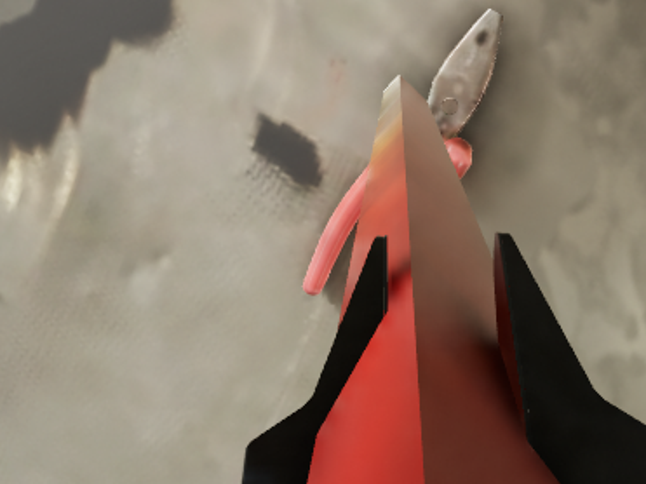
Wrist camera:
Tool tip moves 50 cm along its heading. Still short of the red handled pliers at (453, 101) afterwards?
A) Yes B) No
B
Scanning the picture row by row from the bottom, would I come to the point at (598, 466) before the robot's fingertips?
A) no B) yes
B
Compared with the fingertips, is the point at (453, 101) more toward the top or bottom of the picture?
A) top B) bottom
A
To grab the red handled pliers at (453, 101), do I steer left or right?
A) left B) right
B
